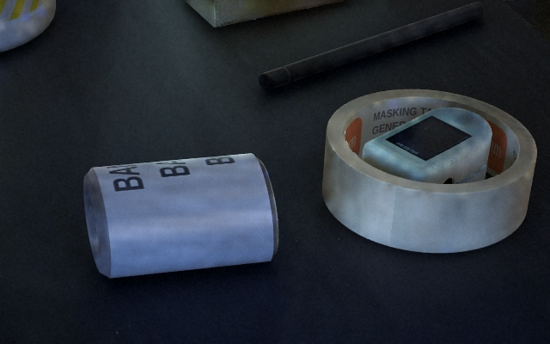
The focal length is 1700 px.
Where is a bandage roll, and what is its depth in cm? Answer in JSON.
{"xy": [224, 221], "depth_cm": 69.7}
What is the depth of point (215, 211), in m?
0.696
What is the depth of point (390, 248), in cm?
74.0
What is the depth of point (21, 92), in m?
0.845
